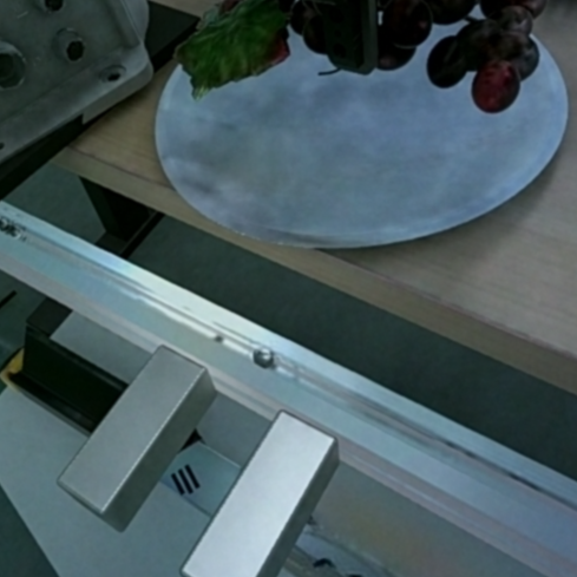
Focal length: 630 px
[request] How far is the spot at <486, 138> from me, looking through this camera?
[reply] around 31.8 cm
[request] Find the distance between the spot at <486, 138> and the spot at <83, 58>.
[reply] around 22.7 cm
[request] Please estimate how far the spot at <28, 80> lies from the spot at <292, 13>.
[reply] around 15.2 cm
[request] Need depth of the spot at <28, 80> from the camera.
[reply] around 33.7 cm
[request] The spot at <322, 212> — depth?
[reply] around 30.0 cm
